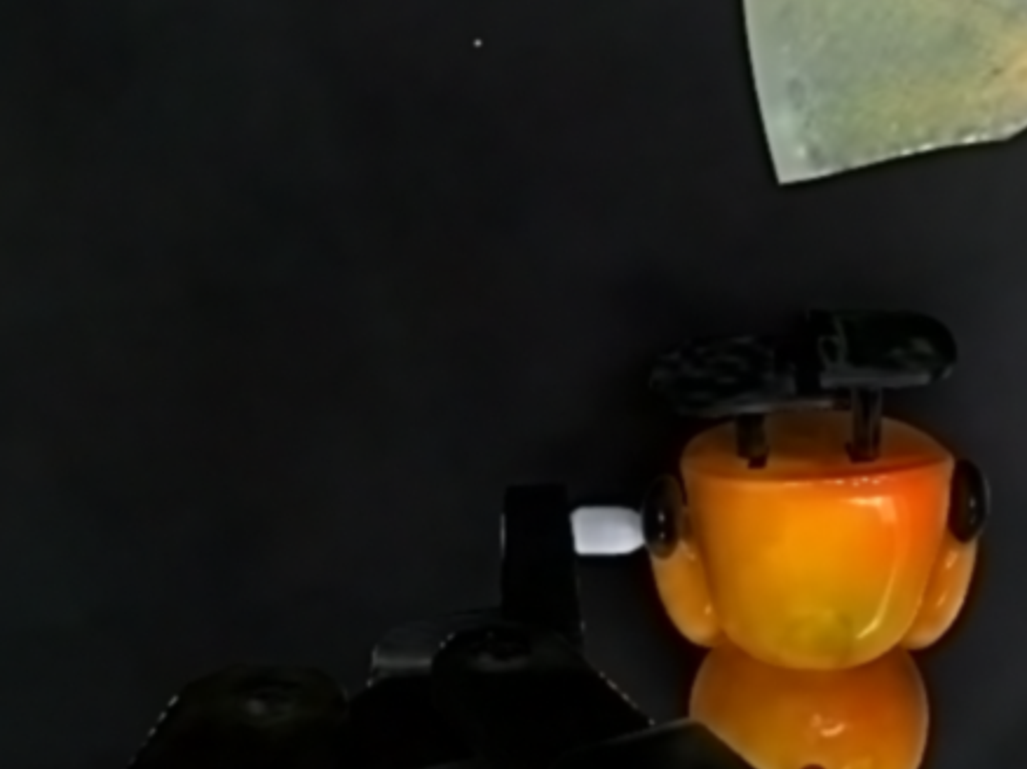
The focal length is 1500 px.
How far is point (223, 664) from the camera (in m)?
0.202
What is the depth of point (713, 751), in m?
0.101
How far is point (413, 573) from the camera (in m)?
0.196
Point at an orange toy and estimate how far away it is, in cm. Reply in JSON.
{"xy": [774, 584], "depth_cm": 17.1}
